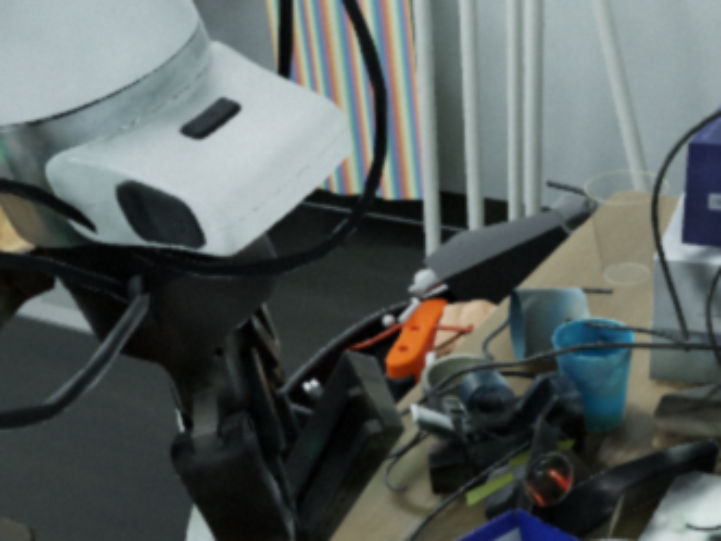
the surface at (680, 455) observed depth ... 106.2cm
the surface at (639, 470) observed depth ... 105.1cm
the surface at (413, 526) observed depth ... 108.3cm
the surface at (213, 513) observed depth ... 45.1cm
the surface at (127, 416) observed depth ... 245.7cm
the surface at (350, 383) observed depth ... 52.8cm
